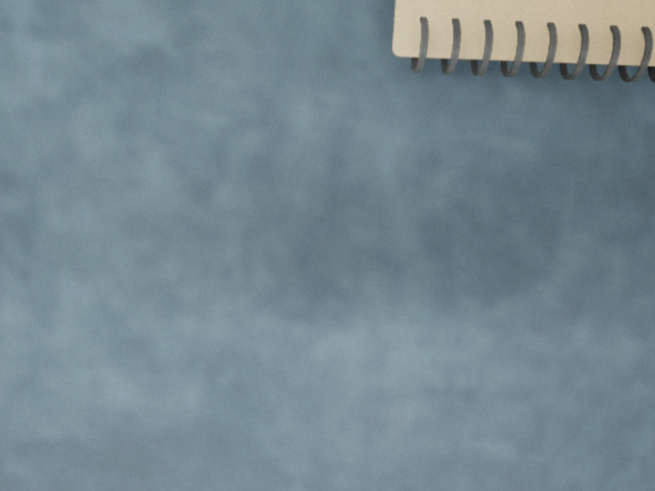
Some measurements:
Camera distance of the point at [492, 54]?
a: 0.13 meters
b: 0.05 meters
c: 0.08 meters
a: 0.13 meters
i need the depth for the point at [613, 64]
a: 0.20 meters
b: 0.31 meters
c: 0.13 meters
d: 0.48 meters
c: 0.13 meters
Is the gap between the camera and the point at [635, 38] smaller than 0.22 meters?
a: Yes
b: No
a: Yes
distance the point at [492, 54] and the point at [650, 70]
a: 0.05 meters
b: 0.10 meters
a: 0.05 meters
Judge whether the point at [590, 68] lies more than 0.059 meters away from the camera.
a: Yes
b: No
a: Yes
